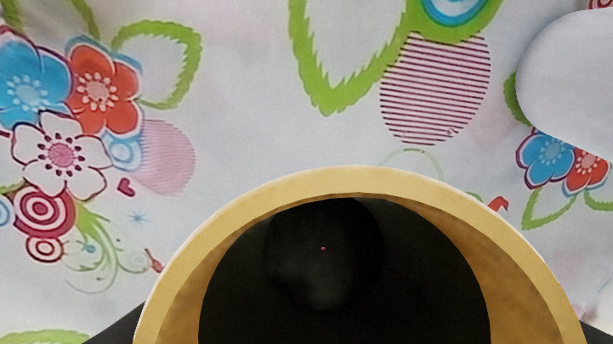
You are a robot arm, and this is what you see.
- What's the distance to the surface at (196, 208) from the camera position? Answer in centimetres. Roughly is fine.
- Around 18 centimetres.
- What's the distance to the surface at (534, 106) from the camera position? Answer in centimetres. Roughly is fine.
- Around 17 centimetres.
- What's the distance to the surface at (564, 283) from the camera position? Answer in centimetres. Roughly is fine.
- Around 25 centimetres.
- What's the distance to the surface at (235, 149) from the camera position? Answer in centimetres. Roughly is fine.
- Around 17 centimetres.
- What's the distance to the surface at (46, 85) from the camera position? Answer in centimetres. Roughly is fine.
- Around 14 centimetres.
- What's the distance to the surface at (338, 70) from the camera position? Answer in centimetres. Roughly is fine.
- Around 16 centimetres.
